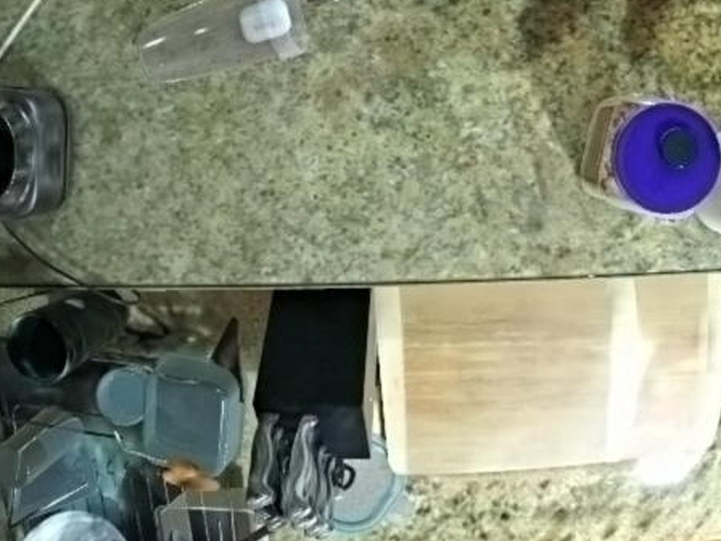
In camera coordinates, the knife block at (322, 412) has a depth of 902 mm.
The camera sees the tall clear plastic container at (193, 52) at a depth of 860 mm.
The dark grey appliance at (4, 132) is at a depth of 875 mm.
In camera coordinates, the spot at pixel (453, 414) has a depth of 1083 mm.
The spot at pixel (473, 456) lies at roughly 1091 mm from the camera.
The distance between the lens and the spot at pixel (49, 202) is 946 mm.
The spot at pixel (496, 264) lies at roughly 949 mm from the camera.
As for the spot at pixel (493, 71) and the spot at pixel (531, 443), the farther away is the spot at pixel (531, 443).
